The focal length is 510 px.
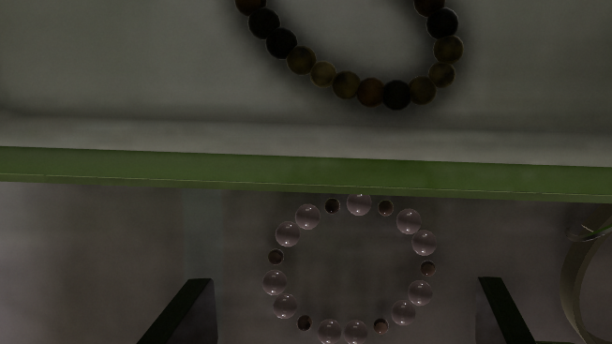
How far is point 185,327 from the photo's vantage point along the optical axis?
13.5 cm

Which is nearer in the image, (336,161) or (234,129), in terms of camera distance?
(336,161)

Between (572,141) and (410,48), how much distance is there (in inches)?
2.36

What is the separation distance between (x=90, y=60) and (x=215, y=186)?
101 millimetres

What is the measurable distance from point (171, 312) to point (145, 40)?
9.1cm

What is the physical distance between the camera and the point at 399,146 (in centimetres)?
14.9

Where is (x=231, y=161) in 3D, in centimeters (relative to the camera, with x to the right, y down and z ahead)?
(-1.8, -0.3, 12.6)

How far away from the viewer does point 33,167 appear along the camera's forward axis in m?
0.117

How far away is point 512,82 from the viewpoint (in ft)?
0.525

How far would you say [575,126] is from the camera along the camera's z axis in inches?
6.19

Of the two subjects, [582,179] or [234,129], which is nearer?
[582,179]

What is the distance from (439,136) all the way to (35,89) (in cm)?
13.7

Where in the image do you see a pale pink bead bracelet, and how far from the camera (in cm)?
(410, 226), 16.7 cm

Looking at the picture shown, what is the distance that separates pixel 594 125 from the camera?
156mm

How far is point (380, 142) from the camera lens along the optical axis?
155 mm

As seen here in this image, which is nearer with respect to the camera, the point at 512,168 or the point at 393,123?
the point at 512,168

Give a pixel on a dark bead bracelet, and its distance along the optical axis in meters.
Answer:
[246, 4], 0.161 meters

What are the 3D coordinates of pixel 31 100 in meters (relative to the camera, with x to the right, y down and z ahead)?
(-0.092, -0.025, 0.183)

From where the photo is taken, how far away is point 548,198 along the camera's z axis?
0.310 feet
